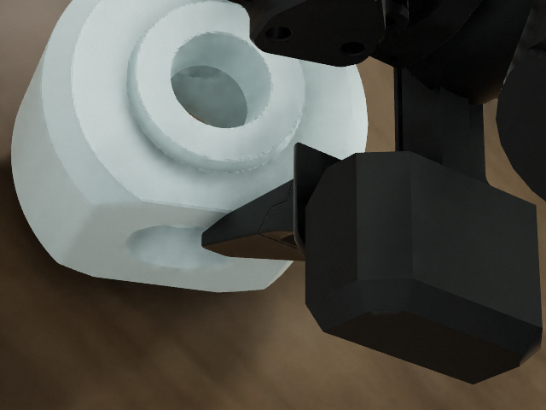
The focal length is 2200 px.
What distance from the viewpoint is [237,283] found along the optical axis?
0.648 metres

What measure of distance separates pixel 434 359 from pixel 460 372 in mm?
11

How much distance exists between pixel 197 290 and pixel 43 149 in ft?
0.304

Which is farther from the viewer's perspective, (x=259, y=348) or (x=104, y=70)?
(x=259, y=348)

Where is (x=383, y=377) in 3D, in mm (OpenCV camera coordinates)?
(34, 54, 685)

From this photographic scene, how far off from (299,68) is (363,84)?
10.9 cm

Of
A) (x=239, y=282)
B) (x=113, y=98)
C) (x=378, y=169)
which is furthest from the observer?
(x=239, y=282)

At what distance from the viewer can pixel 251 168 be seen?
602 millimetres

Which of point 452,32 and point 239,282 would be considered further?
point 239,282

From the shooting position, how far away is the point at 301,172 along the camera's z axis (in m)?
0.542

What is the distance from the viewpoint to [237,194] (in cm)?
59.9

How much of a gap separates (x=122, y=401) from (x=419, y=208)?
0.567 ft

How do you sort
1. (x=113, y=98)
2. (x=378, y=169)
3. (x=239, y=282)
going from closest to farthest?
(x=378, y=169)
(x=113, y=98)
(x=239, y=282)

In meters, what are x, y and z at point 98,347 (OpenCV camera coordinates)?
(-0.053, 0.043, 0.664)

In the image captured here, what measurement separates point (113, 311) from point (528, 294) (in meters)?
0.174

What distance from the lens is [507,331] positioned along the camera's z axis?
52.8 centimetres

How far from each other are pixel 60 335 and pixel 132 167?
0.288ft

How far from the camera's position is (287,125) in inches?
23.77

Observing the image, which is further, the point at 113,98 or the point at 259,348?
the point at 259,348

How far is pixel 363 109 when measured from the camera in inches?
24.67

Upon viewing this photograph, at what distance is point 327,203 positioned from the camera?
1.727 ft

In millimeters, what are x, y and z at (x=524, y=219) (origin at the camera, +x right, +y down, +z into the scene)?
(62, 3, 543)

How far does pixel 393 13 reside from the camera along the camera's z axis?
19.96 inches
